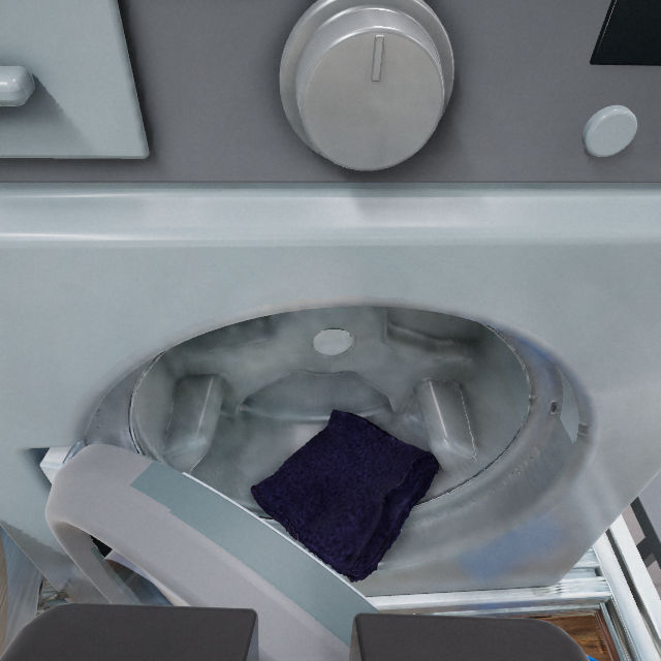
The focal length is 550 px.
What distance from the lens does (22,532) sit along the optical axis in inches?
12.45

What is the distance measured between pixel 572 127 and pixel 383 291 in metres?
0.080

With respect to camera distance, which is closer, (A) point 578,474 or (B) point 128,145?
(B) point 128,145

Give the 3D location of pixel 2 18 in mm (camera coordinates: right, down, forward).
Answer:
(-82, -79, 139)

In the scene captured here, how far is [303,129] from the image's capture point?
0.163 meters

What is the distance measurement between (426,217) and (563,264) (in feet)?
0.175

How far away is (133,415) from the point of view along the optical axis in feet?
1.018

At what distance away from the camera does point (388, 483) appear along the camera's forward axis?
40.0 centimetres

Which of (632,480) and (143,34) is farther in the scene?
(632,480)

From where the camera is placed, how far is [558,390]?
0.969 ft

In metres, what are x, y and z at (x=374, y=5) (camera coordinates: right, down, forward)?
(0.011, -0.082, 0.140)

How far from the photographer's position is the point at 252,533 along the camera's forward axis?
0.153m

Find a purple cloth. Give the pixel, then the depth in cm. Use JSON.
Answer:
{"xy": [350, 491], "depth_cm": 40.7}

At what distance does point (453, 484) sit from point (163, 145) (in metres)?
0.303

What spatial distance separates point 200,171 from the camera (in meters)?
0.178

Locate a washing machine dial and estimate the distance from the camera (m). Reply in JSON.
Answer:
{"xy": [367, 89], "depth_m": 0.144}

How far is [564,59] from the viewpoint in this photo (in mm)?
160

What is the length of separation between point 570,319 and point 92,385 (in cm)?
19.4

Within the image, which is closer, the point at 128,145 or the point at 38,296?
the point at 128,145
